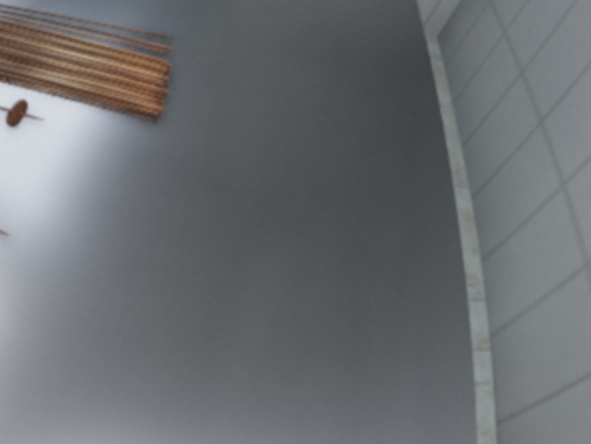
[request] Would you say pixel x=94, y=381 is behind pixel x=159, y=121, depth-wise, from the camera's view? Write 1 for yes and 0 for no.
[reply] 0
[request] In this picture, how far from the camera is pixel x=69, y=256? No need to be exact.
[reply] around 45 cm
[request] What's the distance from my viewpoint to pixel x=494, y=329? No need to be exact.
[reply] around 170 cm
[request] Estimate the distance between the camera and pixel x=181, y=396. No need to be exact.
[reply] around 42 cm
[request] I'd like the distance from the camera to pixel x=427, y=113. No need to be exact.
[reply] around 81 cm
